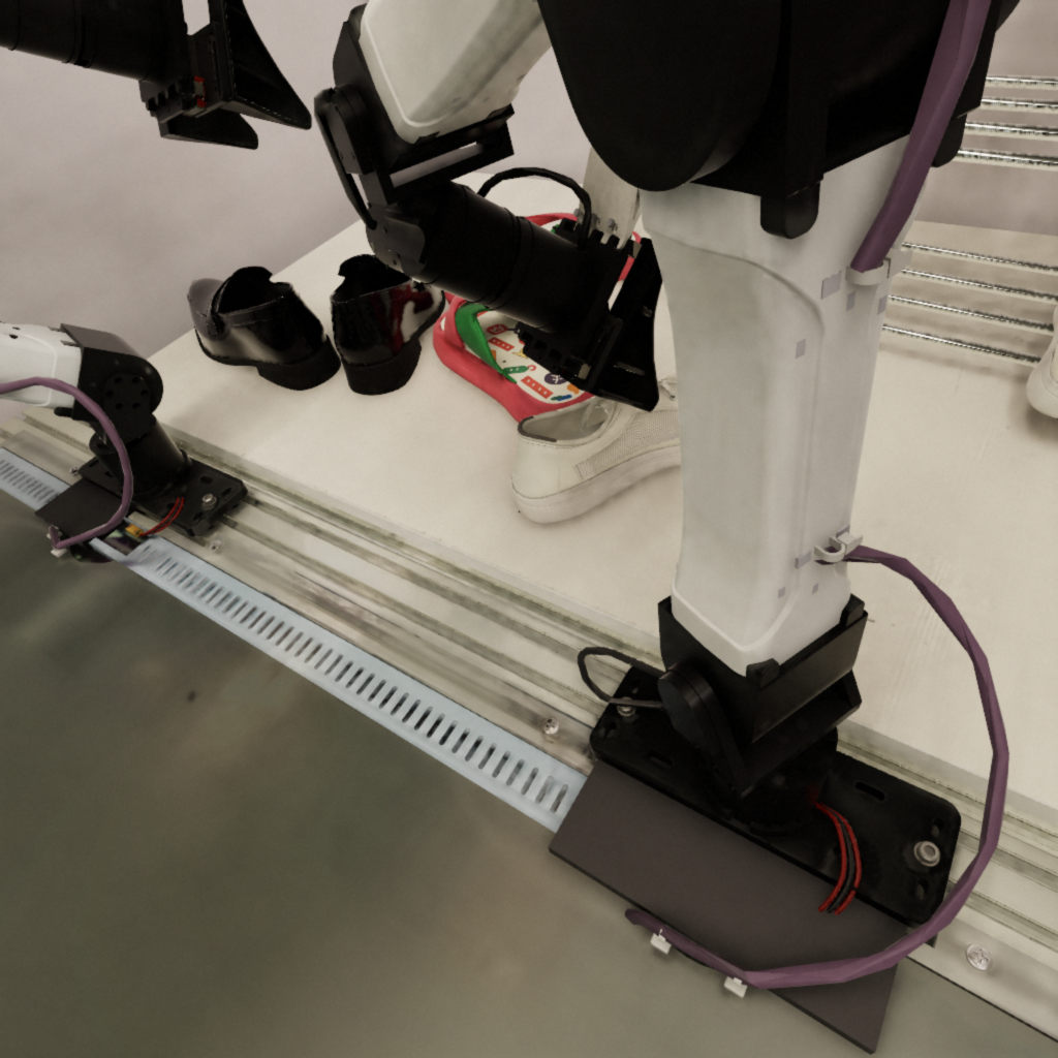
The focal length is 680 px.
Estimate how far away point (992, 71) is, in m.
0.730
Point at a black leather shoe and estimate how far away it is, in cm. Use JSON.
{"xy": [251, 315], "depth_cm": 74.3}
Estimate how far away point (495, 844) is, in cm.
41.3
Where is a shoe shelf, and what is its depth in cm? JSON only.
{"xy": [1033, 327], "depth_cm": 63.9}
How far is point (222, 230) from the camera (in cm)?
97.9
